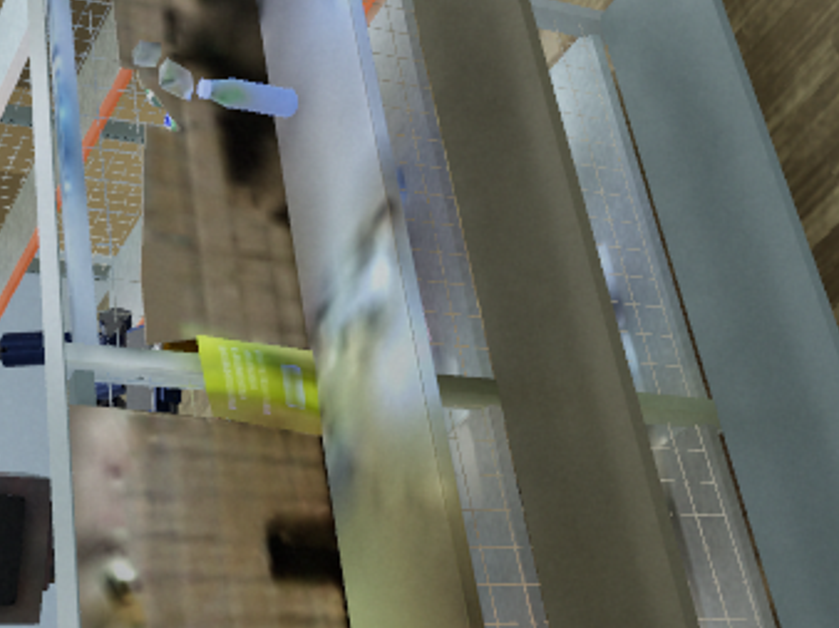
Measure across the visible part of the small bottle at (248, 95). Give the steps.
Actual size: about 14.8 cm
Edges: (211, 89), (297, 105)
Size in the image = sqrt((297 - 211)^2 + (105 - 89)^2) = 87 px
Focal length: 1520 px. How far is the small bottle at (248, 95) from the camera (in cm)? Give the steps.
Depth = focal length * actual size / size in the image = 1520 * 14.8 / 87 = 258.6 cm
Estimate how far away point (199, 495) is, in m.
2.15
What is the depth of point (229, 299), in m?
2.37
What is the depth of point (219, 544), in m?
2.13
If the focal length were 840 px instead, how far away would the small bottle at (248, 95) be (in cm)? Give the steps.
Depth = focal length * actual size / size in the image = 840 * 14.8 / 87 = 142.9 cm
